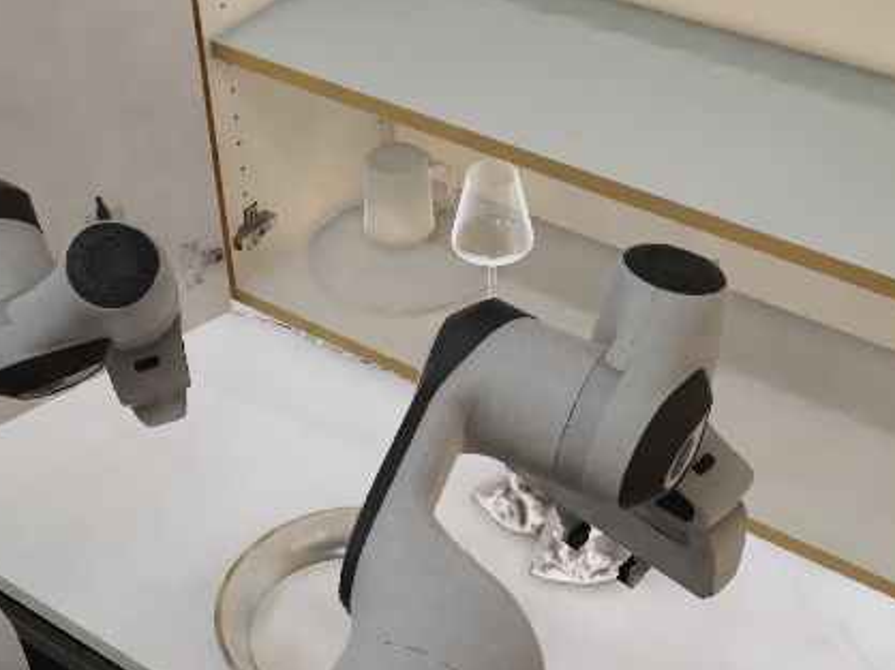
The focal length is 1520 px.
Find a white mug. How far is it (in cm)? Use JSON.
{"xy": [395, 210], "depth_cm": 169.8}
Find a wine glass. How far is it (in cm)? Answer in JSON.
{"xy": [502, 240], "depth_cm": 148.2}
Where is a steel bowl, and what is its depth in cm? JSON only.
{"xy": [262, 576], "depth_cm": 179.0}
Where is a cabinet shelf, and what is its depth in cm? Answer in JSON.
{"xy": [769, 148], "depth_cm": 132.7}
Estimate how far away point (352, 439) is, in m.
2.014
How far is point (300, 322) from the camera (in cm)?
166.4
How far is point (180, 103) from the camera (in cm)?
151.9
